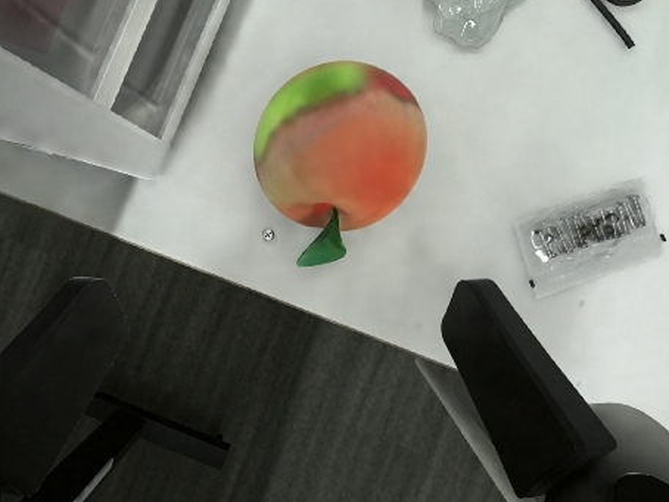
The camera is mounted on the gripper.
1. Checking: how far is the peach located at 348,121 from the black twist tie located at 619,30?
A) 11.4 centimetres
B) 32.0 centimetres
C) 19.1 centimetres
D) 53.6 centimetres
C) 19.1 centimetres
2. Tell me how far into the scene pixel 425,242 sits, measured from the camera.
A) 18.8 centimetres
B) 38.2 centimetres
A) 18.8 centimetres
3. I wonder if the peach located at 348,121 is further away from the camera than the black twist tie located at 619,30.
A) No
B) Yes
A) No
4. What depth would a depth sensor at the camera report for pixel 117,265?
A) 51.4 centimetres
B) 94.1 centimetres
B) 94.1 centimetres
